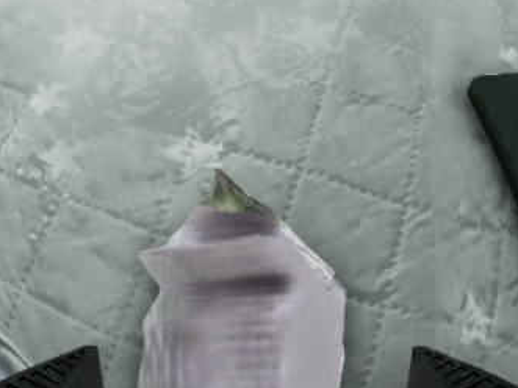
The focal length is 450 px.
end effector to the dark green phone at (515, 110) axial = 73 mm
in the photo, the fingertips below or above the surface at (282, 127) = Below
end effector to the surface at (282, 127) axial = 78 mm
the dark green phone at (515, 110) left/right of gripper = Right
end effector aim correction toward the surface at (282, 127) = Right by 13 mm, then up by 83 mm
